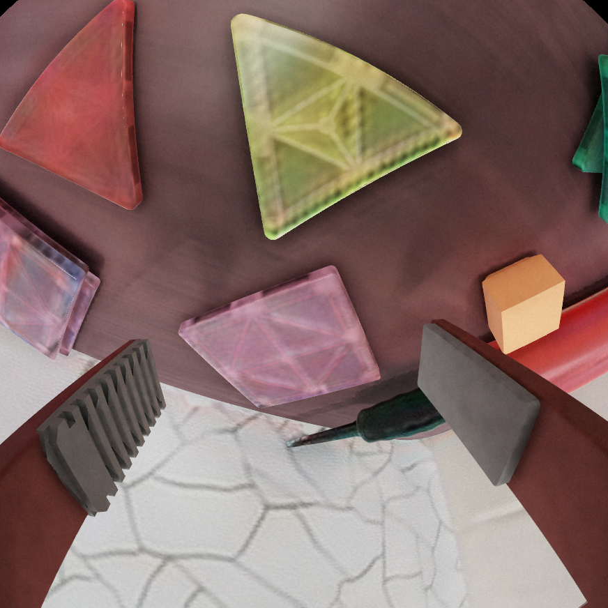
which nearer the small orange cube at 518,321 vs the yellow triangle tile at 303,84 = the yellow triangle tile
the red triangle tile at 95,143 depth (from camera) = 67 millimeters
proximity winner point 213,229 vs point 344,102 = point 344,102
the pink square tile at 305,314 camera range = 117 millimeters
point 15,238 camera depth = 71 millimeters
